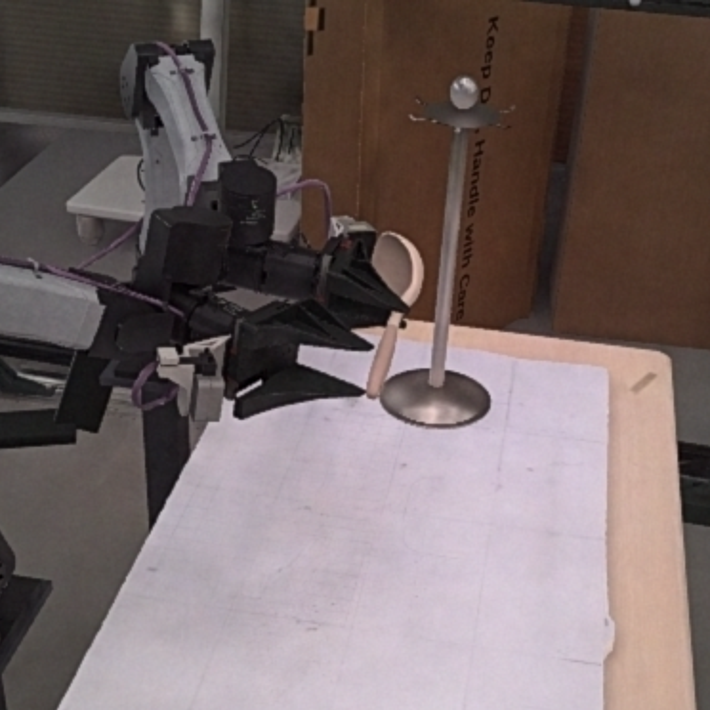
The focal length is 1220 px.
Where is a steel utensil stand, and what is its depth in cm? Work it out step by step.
Pixel: (453, 392)
Opposite edges: (432, 429), (461, 76)
Span in pixels = sqrt((461 - 432)**2 + (429 - 76)**2) = 354 px
Physical span ~ 44.4 cm
Distance from the camera = focal length * physical span / span in pixels = 1220 * 44.4 / 354 = 153.0 cm
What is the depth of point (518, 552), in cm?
134.6
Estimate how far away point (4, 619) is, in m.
1.198
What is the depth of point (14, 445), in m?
1.877
